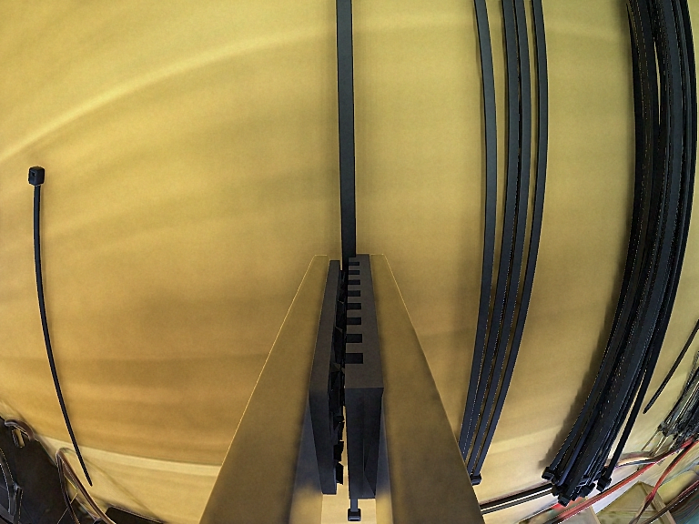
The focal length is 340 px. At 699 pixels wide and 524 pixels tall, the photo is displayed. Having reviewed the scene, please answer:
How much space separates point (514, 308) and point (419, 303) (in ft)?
0.10

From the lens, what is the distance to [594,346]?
0.10m

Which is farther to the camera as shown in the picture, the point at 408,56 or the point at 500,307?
the point at 500,307

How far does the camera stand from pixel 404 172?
0.08 meters

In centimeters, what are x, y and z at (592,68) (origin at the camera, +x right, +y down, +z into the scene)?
(6.6, -5.2, 6.6)

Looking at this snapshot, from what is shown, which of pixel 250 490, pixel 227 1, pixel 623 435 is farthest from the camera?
pixel 623 435

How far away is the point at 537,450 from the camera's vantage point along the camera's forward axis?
0.392 feet

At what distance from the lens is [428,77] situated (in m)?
0.07

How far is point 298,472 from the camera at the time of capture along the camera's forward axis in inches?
1.01

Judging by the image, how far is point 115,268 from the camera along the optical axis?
0.289 feet

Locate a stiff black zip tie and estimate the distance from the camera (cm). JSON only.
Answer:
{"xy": [347, 134], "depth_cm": 5.8}

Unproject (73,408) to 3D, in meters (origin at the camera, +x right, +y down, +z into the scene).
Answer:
(-0.131, 0.069, 0.115)

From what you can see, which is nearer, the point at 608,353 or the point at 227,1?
the point at 227,1

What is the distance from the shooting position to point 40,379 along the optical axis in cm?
11.0

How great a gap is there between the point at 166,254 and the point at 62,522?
0.26 meters

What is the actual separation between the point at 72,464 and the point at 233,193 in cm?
21.2

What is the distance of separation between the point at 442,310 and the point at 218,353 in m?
0.07

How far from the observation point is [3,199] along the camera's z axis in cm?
7.9
